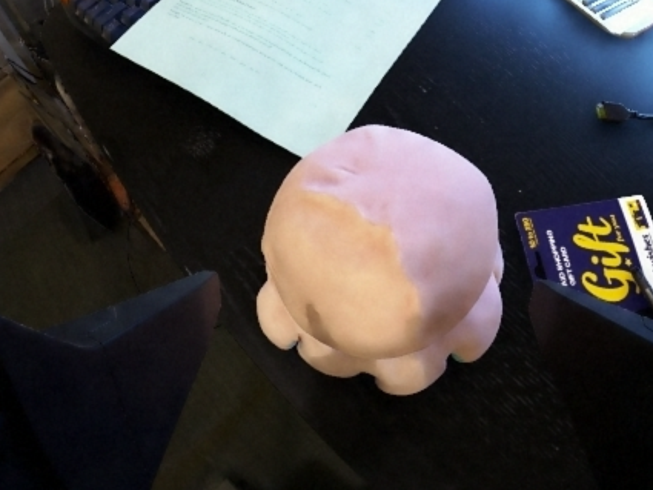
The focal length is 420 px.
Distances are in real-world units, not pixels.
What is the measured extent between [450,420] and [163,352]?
0.212 metres

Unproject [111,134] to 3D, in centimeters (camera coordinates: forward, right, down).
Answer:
(32.2, -18.6, -9.2)

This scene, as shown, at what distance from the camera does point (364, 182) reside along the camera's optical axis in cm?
16.6

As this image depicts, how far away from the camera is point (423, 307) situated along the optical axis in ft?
0.498

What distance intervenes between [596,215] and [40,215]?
137.8cm

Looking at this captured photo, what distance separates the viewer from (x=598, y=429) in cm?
7.3

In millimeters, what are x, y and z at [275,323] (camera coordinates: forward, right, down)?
(234, -28, 44)

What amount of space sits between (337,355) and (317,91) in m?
0.212

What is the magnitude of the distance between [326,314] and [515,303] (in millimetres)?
162

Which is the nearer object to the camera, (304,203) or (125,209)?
(304,203)

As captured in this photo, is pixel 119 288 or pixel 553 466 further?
pixel 119 288

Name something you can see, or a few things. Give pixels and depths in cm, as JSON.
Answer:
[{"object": "stuffed octopus", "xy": [391, 271], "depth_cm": 15.0}, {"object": "white paper sheet", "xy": [292, 5], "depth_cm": 34.3}]

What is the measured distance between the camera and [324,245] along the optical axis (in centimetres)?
16.3

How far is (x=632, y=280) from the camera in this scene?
26.3 cm

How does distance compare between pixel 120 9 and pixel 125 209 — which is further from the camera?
pixel 125 209

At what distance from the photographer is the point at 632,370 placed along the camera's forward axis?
0.214 ft

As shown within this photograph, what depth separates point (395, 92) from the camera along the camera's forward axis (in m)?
0.328

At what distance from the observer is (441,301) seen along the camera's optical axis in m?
0.156
